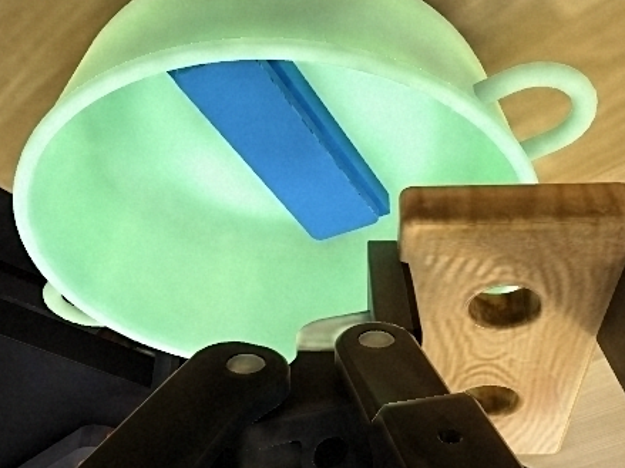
Camera-wise, the surface at x=229, y=293 or the blue rectangular block at x=272, y=117, which is closer?
A) the blue rectangular block at x=272, y=117
B) the surface at x=229, y=293
Answer: A)
What's the distance from my viewpoint to the surface at x=30, y=336?
A) 0.42 meters
B) 0.92 meters
Answer: A)
Order the surface at x=553, y=465 and the surface at x=368, y=424 by distance to the camera: which is closest?
A) the surface at x=368, y=424
B) the surface at x=553, y=465
Answer: A)
Please report the distance between the lens and the surface at x=164, y=259.
A) 0.15 meters
B) 0.32 meters
Answer: B)
Camera-to-surface at x=598, y=418 range?
A) 0.25 meters
B) 0.47 meters
Answer: B)
What's the range from the camera to the surface at x=80, y=370?
A) 0.24 meters
B) 0.43 meters
C) 0.80 meters
D) 0.13 meters
Answer: B)
